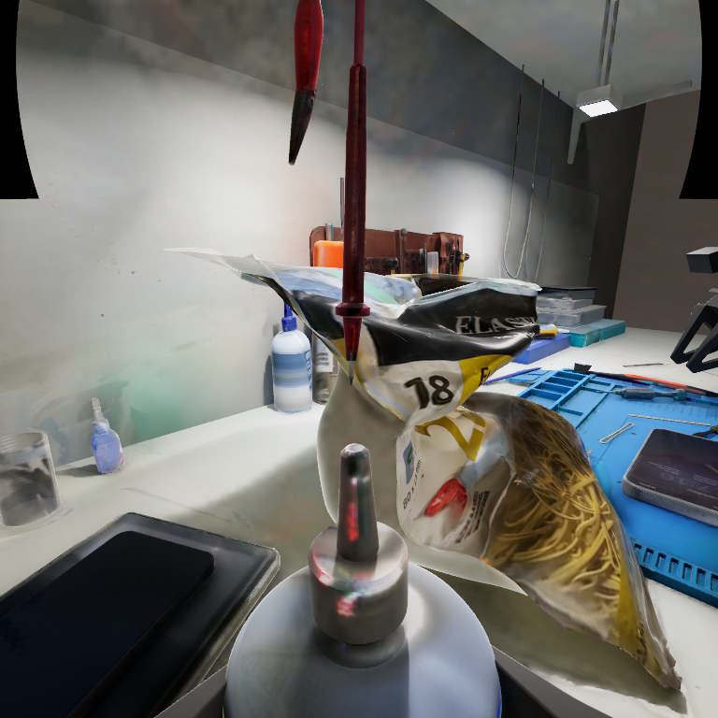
Who's farther from the camera here, the bottle at (299, 391) or the teal plastic box at (596, 331)? the teal plastic box
Is point (317, 251) or the phone at (672, 474) the nearer one? the phone at (672, 474)
How far into the scene is point (267, 33), counting from the camera? 43.6 centimeters
